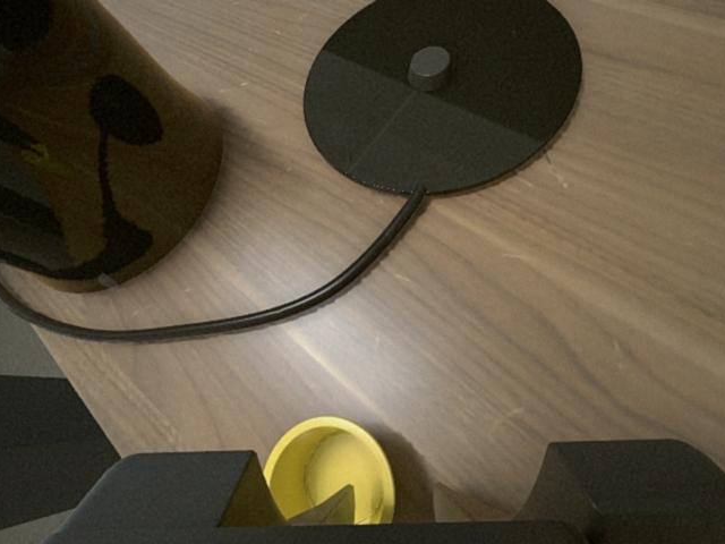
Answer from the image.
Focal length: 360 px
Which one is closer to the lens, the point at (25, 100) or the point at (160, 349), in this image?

the point at (25, 100)

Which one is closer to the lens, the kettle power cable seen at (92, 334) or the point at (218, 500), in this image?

the point at (218, 500)

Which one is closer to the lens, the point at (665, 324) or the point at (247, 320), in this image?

the point at (665, 324)

